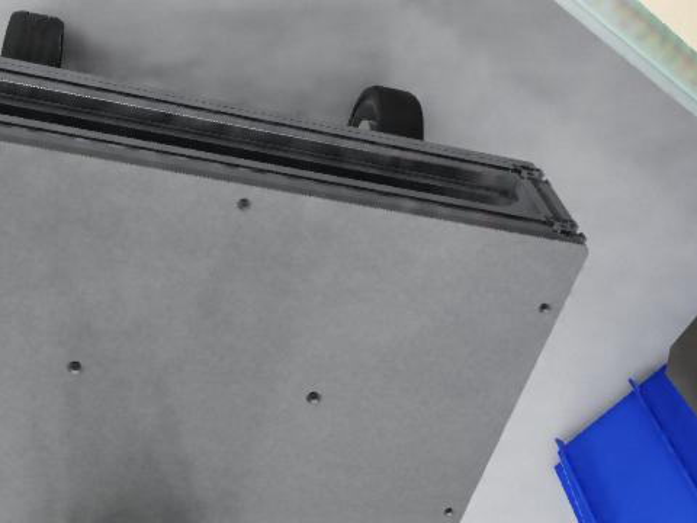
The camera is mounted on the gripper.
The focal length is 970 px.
How far does the spot at (427, 234) lie from the point of view of this shot in inches? Number only.
Answer:
27.9
How far does the spot at (292, 352) lie from the point of view of this shot in inches? Number only.
Answer:
29.5
How far does the spot at (240, 419) lie from the point of view of this shot in inches? Number only.
Answer:
30.7
